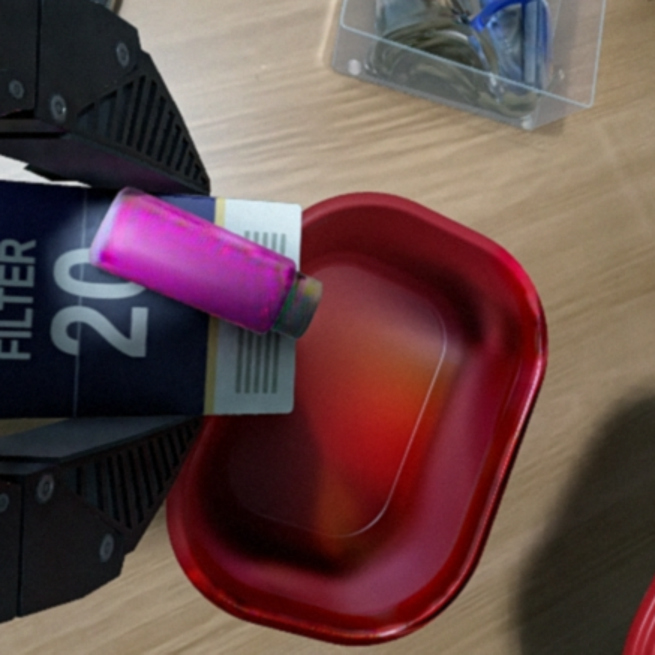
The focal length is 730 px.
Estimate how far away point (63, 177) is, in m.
0.183
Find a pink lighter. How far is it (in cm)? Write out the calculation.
Location: (255, 300)
Opposite edges: (102, 221), (314, 312)
Apparent size = sqrt((314 - 102)^2 + (312 - 221)^2) = 231 px
Physical size: about 5.5 cm
Distance from the camera = focal length * physical size / apparent size = 730 * 5.5 / 231 = 17.4 cm
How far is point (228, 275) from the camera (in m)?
0.183
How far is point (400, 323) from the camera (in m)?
0.332
